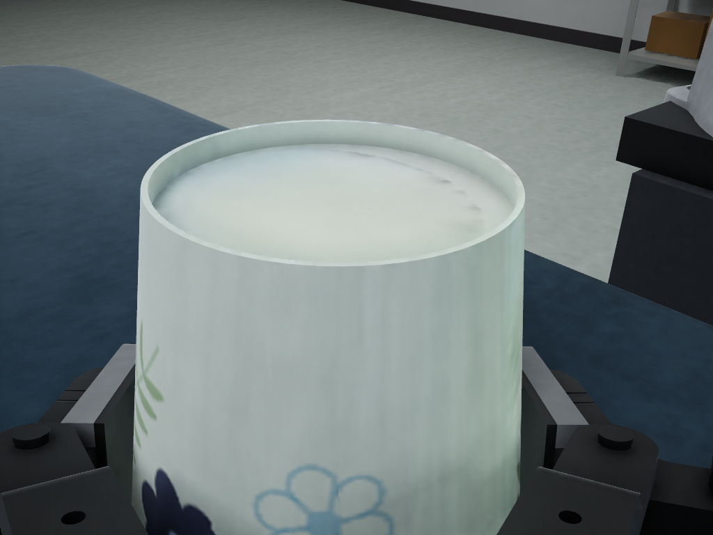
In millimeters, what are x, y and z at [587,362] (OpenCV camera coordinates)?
(70, 29, 225)

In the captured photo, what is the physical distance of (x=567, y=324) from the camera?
243mm

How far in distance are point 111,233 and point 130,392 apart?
0.18m

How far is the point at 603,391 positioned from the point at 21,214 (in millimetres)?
235

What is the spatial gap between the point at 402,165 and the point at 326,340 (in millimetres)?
45

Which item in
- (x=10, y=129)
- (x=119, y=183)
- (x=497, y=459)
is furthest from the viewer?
(x=10, y=129)

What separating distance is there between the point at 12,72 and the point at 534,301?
40.2 centimetres

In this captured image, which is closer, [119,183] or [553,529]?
[553,529]

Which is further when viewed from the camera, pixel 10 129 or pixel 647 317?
pixel 10 129

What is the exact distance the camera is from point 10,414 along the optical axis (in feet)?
0.65

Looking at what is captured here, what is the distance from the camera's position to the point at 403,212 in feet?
0.34

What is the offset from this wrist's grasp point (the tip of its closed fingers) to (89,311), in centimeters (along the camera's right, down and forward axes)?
(-8.1, -1.1, 8.9)

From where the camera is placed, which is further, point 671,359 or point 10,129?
point 10,129

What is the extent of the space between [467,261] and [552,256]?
6.219ft

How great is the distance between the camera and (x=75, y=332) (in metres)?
0.23

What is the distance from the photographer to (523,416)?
0.13 meters

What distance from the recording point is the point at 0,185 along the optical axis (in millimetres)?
330

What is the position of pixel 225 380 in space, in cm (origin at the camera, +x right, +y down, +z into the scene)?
(-1.6, 1.4, 9.1)

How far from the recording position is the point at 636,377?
21.9 centimetres

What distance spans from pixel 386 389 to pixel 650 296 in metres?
0.33

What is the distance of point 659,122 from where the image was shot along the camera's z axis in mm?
368

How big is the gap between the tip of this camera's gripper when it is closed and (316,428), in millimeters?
62

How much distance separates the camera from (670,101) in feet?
1.32

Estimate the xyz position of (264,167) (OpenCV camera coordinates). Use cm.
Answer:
(-1.5, -1.6, 11.9)

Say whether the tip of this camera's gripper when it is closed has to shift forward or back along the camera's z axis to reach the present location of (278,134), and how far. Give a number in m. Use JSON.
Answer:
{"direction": "back", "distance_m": 0.025}

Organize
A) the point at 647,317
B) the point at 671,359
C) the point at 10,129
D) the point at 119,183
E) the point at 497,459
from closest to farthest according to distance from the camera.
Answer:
the point at 497,459
the point at 671,359
the point at 647,317
the point at 119,183
the point at 10,129

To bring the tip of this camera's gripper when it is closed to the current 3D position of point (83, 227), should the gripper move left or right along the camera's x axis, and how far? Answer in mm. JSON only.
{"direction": "left", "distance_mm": 103}
